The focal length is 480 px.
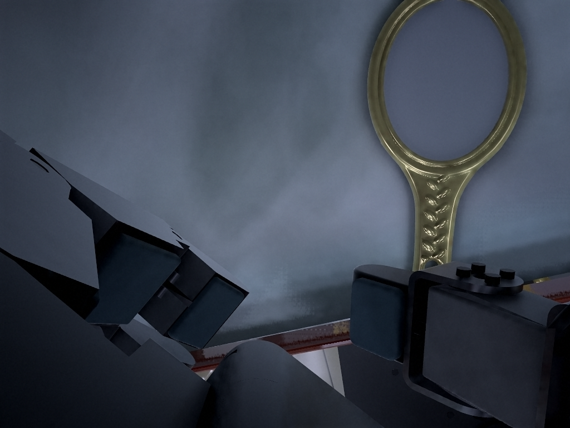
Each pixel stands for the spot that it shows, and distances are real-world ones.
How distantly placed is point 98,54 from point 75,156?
5.3 centimetres

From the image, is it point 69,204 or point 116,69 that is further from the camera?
point 116,69

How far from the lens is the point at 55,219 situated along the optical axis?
64 mm

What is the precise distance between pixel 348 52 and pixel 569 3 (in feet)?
0.308

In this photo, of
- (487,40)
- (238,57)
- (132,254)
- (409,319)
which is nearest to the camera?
(132,254)

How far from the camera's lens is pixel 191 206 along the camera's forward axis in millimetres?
237

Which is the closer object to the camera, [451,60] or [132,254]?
[132,254]

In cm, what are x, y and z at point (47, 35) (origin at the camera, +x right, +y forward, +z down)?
(-12.1, 24.4, -9.1)

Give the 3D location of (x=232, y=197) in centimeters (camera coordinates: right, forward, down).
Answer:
(-2.5, 23.3, -0.8)

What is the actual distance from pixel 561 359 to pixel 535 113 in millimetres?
137

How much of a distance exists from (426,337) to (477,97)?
0.388 ft

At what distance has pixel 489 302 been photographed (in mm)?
118

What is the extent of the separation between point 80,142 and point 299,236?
122 millimetres

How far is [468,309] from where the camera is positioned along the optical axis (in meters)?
0.121

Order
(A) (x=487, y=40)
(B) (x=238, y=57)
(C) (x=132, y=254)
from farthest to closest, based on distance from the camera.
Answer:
(B) (x=238, y=57)
(A) (x=487, y=40)
(C) (x=132, y=254)

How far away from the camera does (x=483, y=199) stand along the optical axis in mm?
214

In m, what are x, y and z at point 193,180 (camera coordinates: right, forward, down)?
(-0.045, 0.236, -0.017)

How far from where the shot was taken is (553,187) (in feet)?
0.684

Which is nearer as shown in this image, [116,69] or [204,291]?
[204,291]

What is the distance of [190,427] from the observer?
0.039m

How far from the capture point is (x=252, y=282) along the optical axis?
234mm

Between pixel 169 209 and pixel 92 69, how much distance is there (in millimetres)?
80

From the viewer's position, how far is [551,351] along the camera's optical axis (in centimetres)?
10.2
